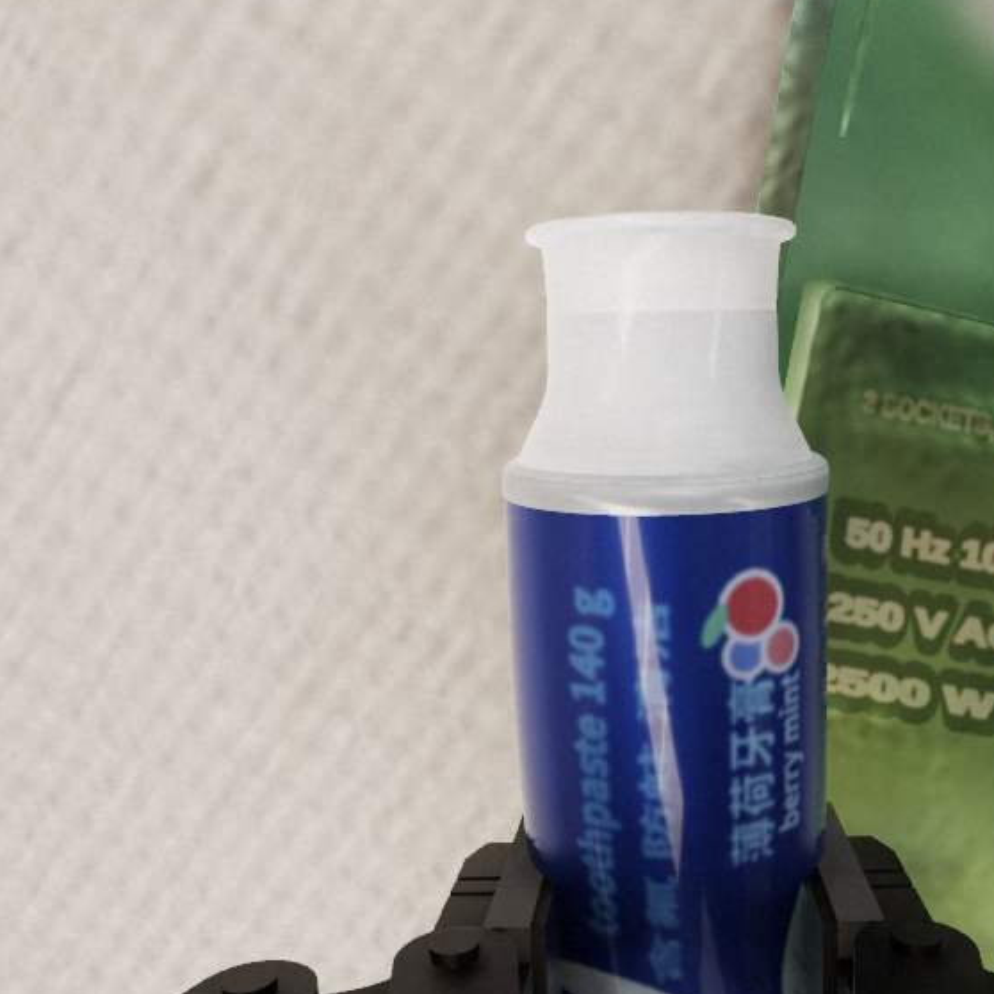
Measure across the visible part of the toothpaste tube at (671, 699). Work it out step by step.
True span ≈ 3.5 cm
Edge pixels: (513, 703), (826, 697)
Apparent span = √((826 − 513)² + (703 − 697)²) = 313 px
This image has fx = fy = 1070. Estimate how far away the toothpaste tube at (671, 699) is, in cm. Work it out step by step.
Depth = focal length × true span ÷ apparent span = 1070 × 3.5 ÷ 313 = 12.0 cm
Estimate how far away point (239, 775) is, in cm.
24.6
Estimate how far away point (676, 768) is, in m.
0.112
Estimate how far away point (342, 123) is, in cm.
21.6
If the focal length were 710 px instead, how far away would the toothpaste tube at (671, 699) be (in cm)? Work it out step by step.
Depth = focal length × true span ÷ apparent span = 710 × 3.5 ÷ 313 = 7.9 cm
